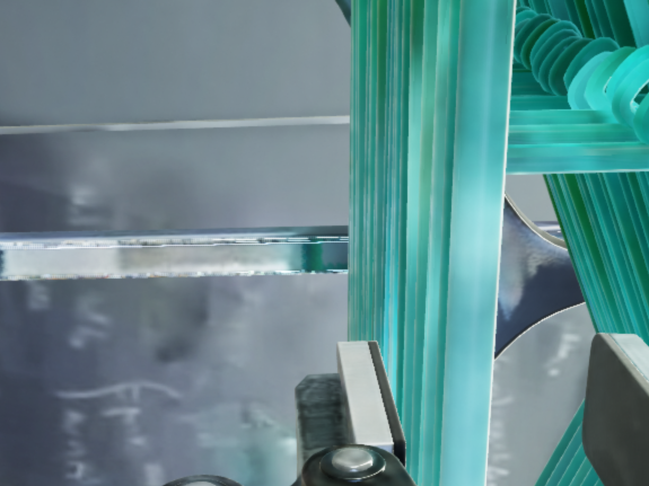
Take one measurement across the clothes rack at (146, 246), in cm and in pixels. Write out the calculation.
Actual size ~ 3.0 cm
Edge pixels: (95, 231), (97, 278)
Size in pixels = sqrt((97 - 95)**2 + (278 - 231)**2) = 47 px
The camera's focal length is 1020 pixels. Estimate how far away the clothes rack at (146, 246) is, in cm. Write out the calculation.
Distance = focal length * actual size / size in pixels = 1020 * 3.0 / 47 = 65.1 cm
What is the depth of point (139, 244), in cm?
62.5
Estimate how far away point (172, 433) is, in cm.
194.1
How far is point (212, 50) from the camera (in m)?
1.454
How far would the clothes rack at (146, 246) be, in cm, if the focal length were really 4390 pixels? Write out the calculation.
Distance = focal length * actual size / size in pixels = 4390 * 3.0 / 47 = 280.2 cm
